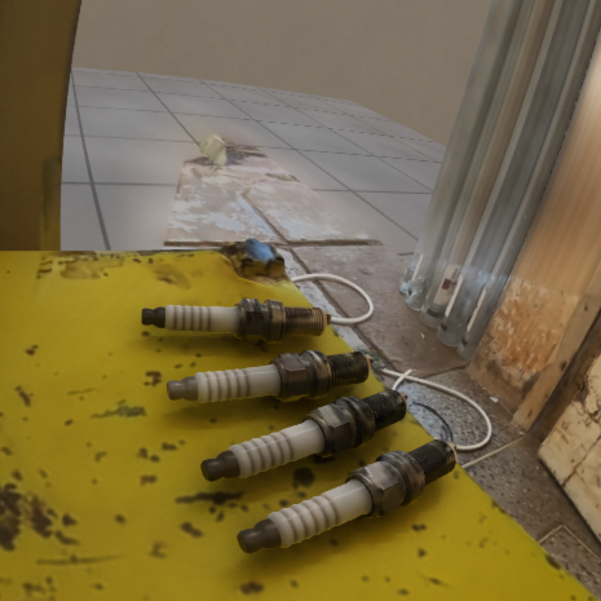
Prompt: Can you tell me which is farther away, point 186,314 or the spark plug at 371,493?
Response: point 186,314

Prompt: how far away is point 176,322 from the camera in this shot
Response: about 8.2 inches

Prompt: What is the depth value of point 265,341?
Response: about 9.0 inches

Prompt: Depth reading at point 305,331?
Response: about 9.0 inches

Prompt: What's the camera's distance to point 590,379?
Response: about 33.0 inches

